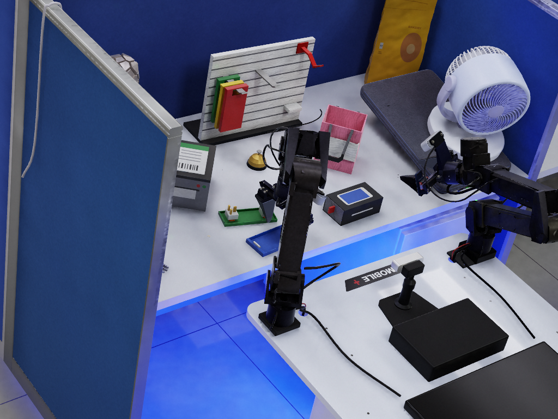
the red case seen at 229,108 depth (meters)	2.93
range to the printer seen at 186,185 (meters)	2.77
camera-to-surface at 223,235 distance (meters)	2.75
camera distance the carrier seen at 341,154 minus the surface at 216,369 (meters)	-0.48
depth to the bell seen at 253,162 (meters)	2.98
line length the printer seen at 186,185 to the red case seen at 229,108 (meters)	0.27
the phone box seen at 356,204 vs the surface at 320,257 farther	surface at 320,257
